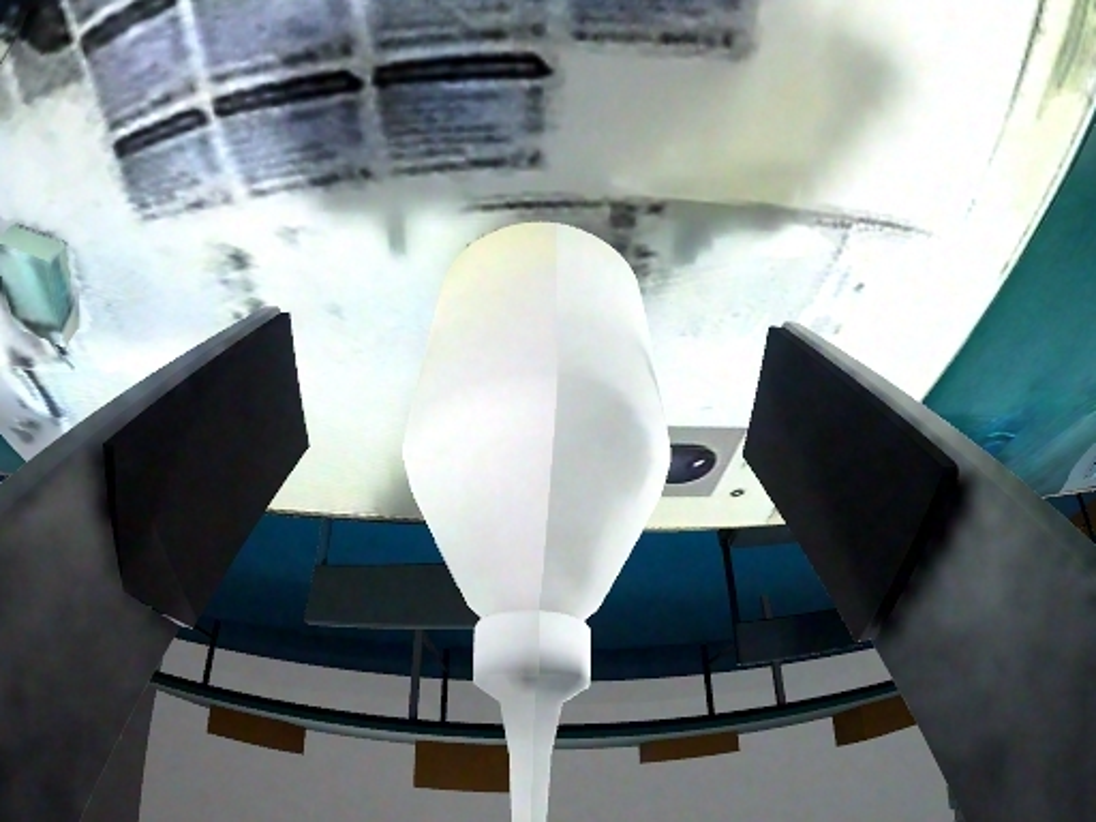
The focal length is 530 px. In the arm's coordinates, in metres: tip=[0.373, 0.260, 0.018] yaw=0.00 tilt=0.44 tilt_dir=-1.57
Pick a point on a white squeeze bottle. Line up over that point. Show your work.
White squeeze bottle: pixel (557, 394)
Going straight down, the gripper lands at: (534, 168)
Error right in the image ≈ 0.007 m
Error up in the image ≈ -0.016 m
Image right, in the arm's axes = (cos(yaw), sin(yaw)) = (cos(0.00), sin(0.00)) = (1.000, 0.000)
Image up, in the arm's axes = (-sin(yaw), cos(yaw)) = (0.000, 1.000)
Move = error right · image right + error up · image up = 0.007 · (1.000, 0.000) + (-0.016) · (0.000, 1.000) = (0.007, -0.016) m
Goal = tip + move = (0.373, 0.260) + (0.007, -0.016) = (0.380, 0.244) m
Distance to move = √(0.007² + (-0.016)²) = 0.017 m
Lined up to begin with (within 0.02 m)? 0.017 < 0.02, so yes
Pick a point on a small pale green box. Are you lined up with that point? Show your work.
Small pale green box: pixel (35, 296)
Going straight down, the gripper lands at: (534, 168)
Error right in the image ≈ -0.229 m
Error up in the image ≈ -0.026 m
Image right, in the arm's axes = (cos(yaw), sin(yaw)) = (cos(0.00), sin(0.00)) = (1.000, 0.000)
Image up, in the arm's axes = (-sin(yaw), cos(yaw)) = (0.000, 1.000)
Move = error right · image right + error up · image up = -0.229 · (1.000, 0.000) + (-0.026) · (0.000, 1.000) = (-0.229, -0.026) m
Goal = tip + move = (0.373, 0.260) + (-0.229, -0.026) = (0.144, 0.234) m
Distance to move = √((-0.229)² + (-0.026)²) = 0.230 m
Lined up (within 0.02 m)? 0.230 ≥ 0.02, so no
